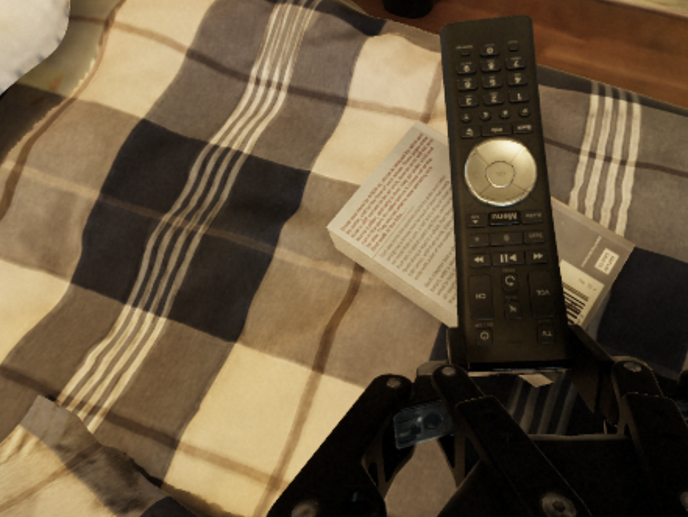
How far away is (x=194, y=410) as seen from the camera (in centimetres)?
27.3

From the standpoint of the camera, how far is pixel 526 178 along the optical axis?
0.495 ft

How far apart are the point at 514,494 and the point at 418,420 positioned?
48 mm

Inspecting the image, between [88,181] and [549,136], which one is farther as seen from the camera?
[88,181]

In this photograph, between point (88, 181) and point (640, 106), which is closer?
point (640, 106)

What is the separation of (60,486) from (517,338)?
298mm

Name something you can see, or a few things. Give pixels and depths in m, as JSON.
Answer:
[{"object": "black remote control", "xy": [506, 216], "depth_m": 0.148}]

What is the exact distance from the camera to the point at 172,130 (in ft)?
1.209

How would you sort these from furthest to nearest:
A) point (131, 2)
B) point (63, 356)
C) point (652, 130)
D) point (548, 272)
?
point (131, 2), point (63, 356), point (652, 130), point (548, 272)

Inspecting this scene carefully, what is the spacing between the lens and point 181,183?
1.143 feet

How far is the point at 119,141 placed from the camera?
0.363 metres

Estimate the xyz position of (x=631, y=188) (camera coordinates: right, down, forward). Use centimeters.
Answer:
(21.9, -5.2, 21.8)

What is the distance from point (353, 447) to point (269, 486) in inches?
7.82

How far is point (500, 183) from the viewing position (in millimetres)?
155

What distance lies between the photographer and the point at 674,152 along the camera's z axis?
221 mm

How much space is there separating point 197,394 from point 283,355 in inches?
2.68

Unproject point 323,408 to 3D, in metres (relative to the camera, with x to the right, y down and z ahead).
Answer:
(-0.007, 0.109, 0.245)

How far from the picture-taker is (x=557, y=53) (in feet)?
3.399
